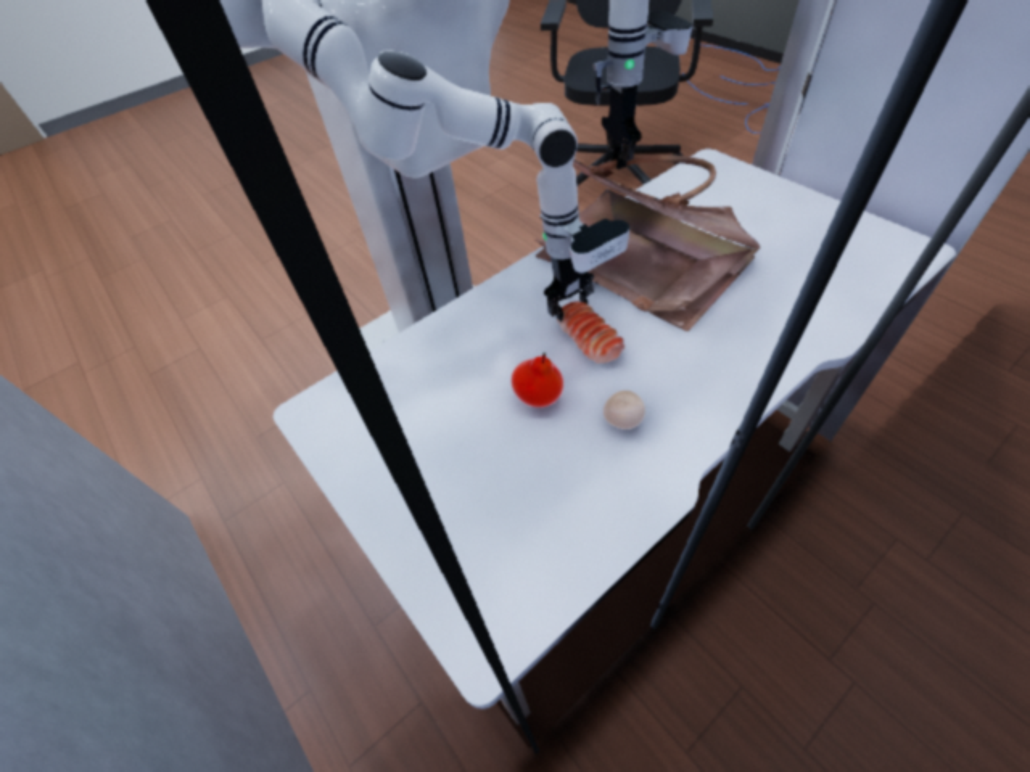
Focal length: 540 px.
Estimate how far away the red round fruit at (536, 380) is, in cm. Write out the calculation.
True span ≈ 8.2 cm
Edge pixels: (521, 363), (555, 401)
Span in pixels = √((555 − 521)² + (401 − 363)²) = 51 px
Distance = focal length × true span ÷ span in pixels = 540 × 8.2 ÷ 51 = 86.8 cm
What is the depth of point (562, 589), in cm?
71.3
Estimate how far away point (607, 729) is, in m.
1.23
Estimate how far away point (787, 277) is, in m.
1.05
